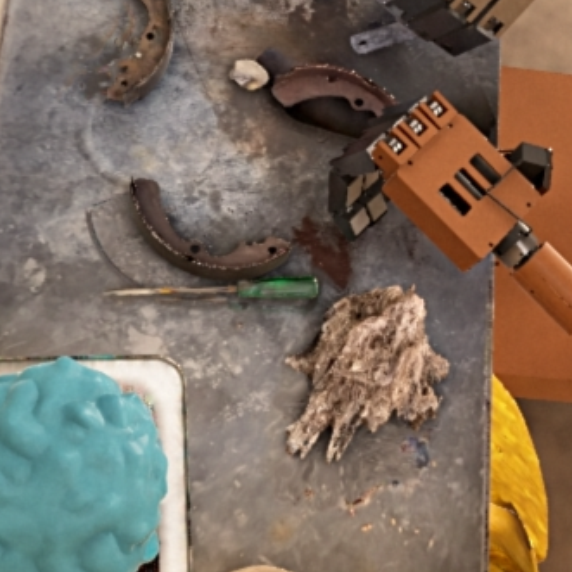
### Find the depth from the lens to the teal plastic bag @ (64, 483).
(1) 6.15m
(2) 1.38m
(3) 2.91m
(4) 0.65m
(4) 0.65m

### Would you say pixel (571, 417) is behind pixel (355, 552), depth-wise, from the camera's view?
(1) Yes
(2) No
(1) Yes

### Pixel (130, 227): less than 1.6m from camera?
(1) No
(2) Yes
(2) Yes

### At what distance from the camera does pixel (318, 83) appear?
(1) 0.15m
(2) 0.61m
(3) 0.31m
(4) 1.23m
(4) 1.23m

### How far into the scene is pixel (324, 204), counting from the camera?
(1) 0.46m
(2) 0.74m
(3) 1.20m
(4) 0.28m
(3) 1.20m

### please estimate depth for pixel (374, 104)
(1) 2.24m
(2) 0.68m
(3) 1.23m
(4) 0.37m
(3) 1.23m

